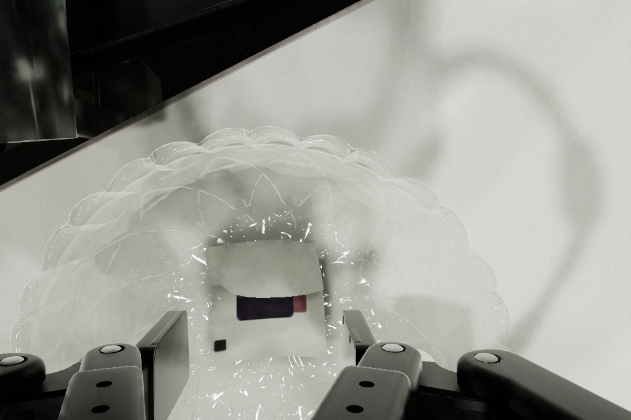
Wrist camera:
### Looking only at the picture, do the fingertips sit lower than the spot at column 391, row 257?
Yes.

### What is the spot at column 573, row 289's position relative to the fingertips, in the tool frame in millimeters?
108 mm right, then 11 mm up, then 22 mm forward.

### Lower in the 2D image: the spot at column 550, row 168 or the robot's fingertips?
The robot's fingertips.

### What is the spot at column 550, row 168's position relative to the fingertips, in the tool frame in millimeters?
99 mm right, then 54 mm up, then 22 mm forward.

